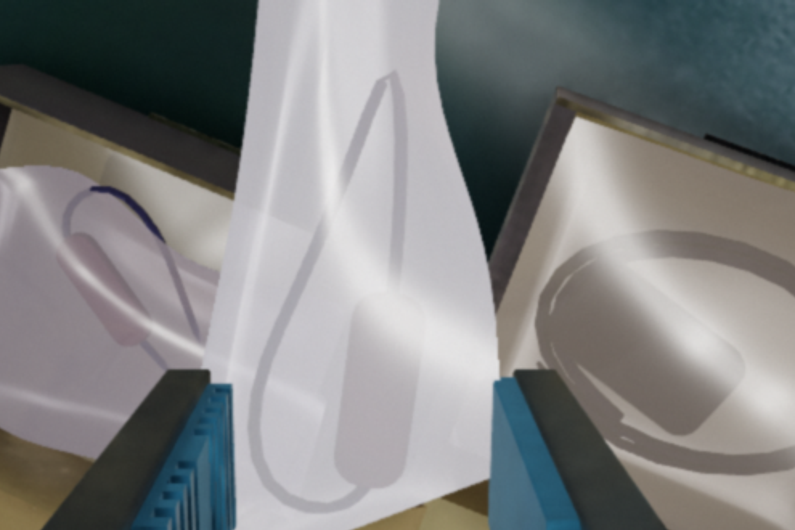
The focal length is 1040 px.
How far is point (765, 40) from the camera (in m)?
0.221
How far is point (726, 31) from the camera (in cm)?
22.2
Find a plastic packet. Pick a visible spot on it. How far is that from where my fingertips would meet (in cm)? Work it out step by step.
Where the fingertips would meet: pixel (361, 450), depth ≈ 14.1 cm
Plastic packet: pixel (366, 272), depth ≈ 12.9 cm
Ahead = object depth - fingertip depth = 12.9 - 14.1 = -1.2 cm
Right of the fingertips ≈ 0.1 cm
Down from the fingertips ≈ -2.4 cm
Distance = sqrt(ahead^2 + right^2 + down^2) = sqrt((-1.2)^2 + 0.1^2 + (-2.4)^2) = 2.7 cm
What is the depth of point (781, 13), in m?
0.219
